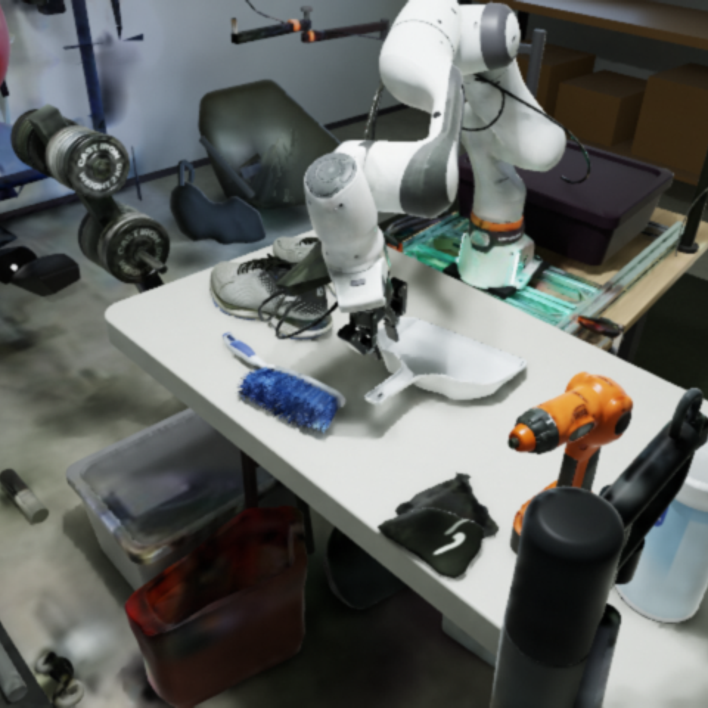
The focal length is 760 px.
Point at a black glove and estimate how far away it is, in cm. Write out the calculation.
Position in the image: (460, 540)
Opposite edges: (405, 513), (473, 558)
Size in the image = √((473 - 405)² + (558 - 513)²) = 82 px
Actual size ≈ 10.6 cm
Distance from the camera = focal length · actual size / size in the image = 760 · 10.6 / 82 = 98.2 cm
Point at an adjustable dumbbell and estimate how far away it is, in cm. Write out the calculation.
Position in the image: (95, 176)
Opposite edges: (58, 181), (80, 125)
Size in the image = √((80 - 58)² + (181 - 125)²) = 60 px
Actual size ≈ 12.3 cm
Distance from the camera = focal length · actual size / size in the image = 760 · 12.3 / 60 = 155.8 cm
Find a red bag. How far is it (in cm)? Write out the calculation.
Position in the image: (179, 629)
Opposite edges: (140, 649), (308, 563)
Size in the image = √((308 - 140)² + (649 - 563)²) = 189 px
Actual size ≈ 38.4 cm
Distance from the camera = focal length · actual size / size in the image = 760 · 38.4 / 189 = 154.4 cm
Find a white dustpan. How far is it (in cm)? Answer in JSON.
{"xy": [455, 356], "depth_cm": 133.2}
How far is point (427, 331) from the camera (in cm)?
138.8
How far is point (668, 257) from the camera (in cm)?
198.6
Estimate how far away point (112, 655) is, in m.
1.79
